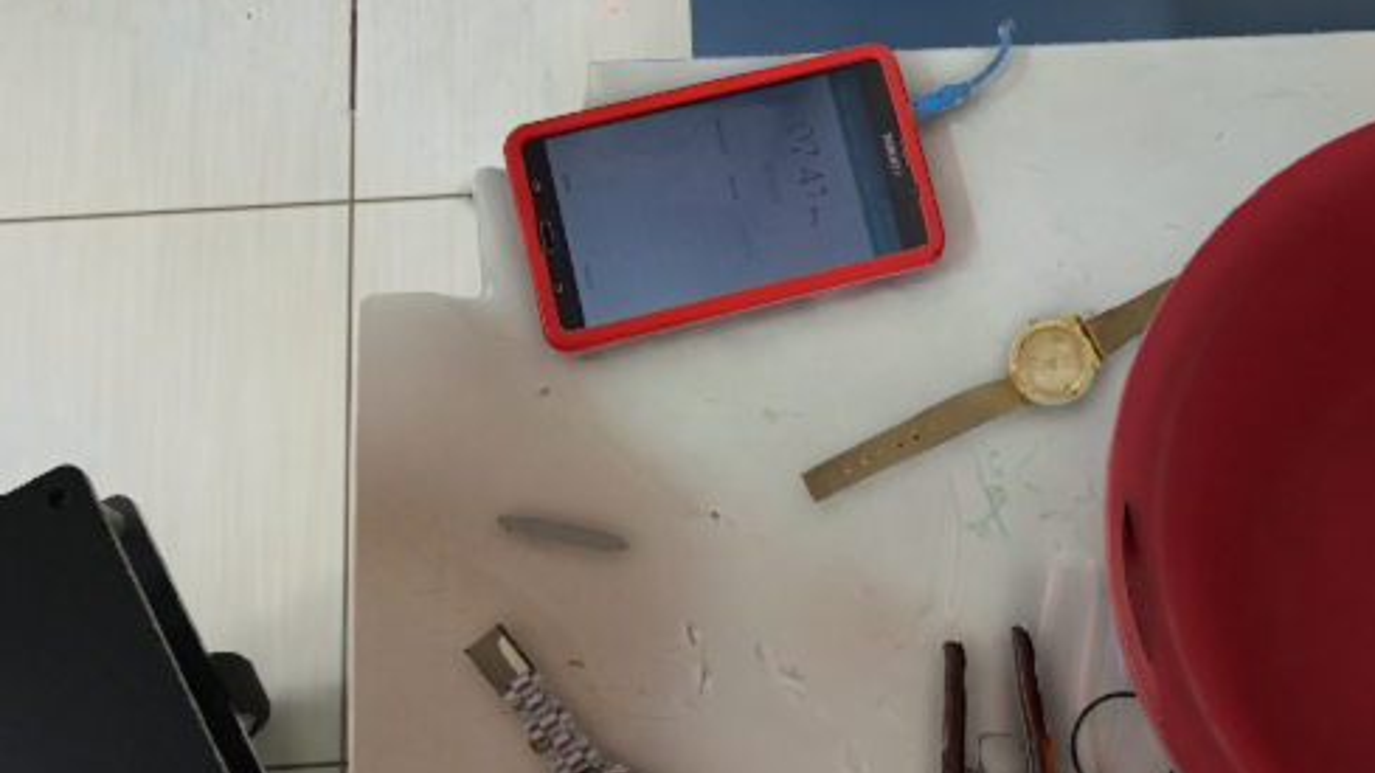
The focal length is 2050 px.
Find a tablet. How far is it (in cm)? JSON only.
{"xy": [802, 133], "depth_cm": 93.9}
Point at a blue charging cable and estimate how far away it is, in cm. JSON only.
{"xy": [932, 102], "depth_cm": 94.5}
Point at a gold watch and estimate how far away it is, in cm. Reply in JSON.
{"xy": [1069, 361], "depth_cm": 91.8}
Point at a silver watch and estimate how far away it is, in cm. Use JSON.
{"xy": [515, 681], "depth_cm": 87.5}
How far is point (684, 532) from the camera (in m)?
0.899
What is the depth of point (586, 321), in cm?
91.0
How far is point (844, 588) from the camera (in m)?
0.892
